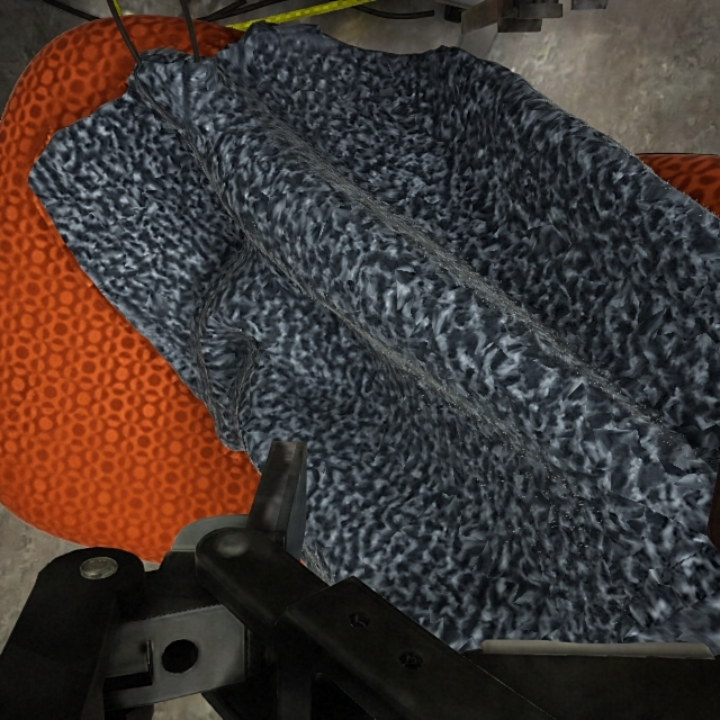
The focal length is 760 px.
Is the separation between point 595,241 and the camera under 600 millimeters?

yes

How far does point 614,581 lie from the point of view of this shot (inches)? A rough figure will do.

14

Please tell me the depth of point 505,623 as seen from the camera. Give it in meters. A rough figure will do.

0.40

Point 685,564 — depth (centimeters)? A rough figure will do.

33

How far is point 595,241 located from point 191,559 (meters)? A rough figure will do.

0.36

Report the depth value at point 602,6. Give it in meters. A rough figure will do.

0.41

